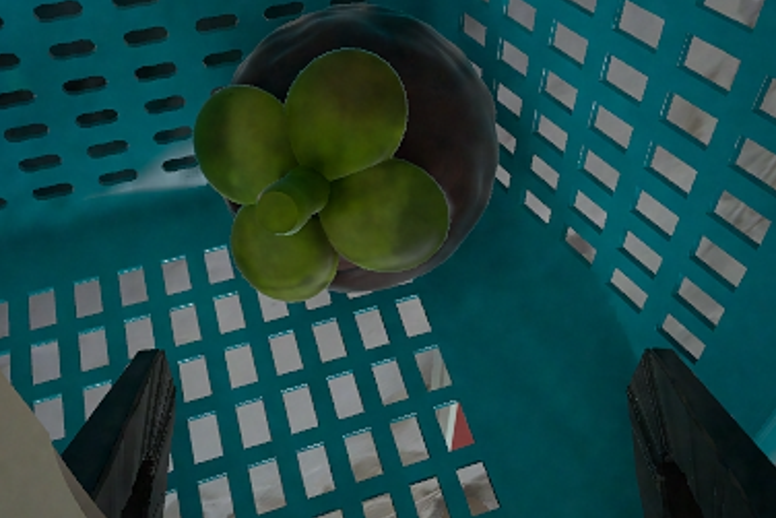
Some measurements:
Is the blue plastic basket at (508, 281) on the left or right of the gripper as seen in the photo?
Right
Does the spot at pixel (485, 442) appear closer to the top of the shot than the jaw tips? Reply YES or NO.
NO
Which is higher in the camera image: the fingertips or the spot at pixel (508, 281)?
The spot at pixel (508, 281)
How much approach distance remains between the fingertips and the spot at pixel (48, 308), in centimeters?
5.7 cm
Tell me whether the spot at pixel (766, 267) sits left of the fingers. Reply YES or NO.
NO
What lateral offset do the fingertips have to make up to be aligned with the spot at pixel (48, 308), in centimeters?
Left by 9.5 cm
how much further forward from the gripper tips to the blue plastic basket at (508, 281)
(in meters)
0.045 m
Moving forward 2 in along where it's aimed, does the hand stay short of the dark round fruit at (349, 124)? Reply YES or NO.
NO
